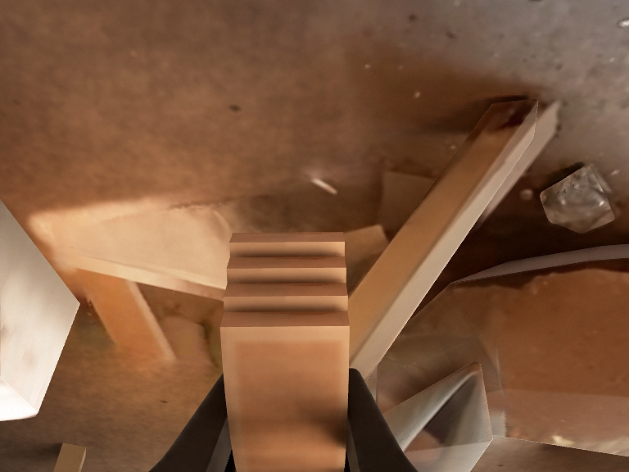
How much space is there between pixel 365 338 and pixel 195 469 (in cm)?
44.5

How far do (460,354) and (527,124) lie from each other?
249 mm

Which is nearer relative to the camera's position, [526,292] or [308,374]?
[308,374]

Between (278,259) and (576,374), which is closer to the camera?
(278,259)

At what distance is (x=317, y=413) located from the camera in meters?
0.113

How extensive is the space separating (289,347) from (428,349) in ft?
2.085

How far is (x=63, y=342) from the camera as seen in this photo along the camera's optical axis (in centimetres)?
19.4

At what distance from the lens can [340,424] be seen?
0.376ft

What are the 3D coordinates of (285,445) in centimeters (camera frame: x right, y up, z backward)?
(-0.5, -3.8, -11.8)

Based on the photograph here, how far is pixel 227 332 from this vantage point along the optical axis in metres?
0.105

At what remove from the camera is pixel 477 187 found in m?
0.594

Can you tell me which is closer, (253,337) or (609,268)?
(253,337)

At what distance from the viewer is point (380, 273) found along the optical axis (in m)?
0.563

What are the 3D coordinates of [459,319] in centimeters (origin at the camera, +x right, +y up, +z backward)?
(15.3, -8.8, -67.9)

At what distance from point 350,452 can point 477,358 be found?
0.603 meters

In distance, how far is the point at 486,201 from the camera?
62.6 cm

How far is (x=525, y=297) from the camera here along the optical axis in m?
0.656

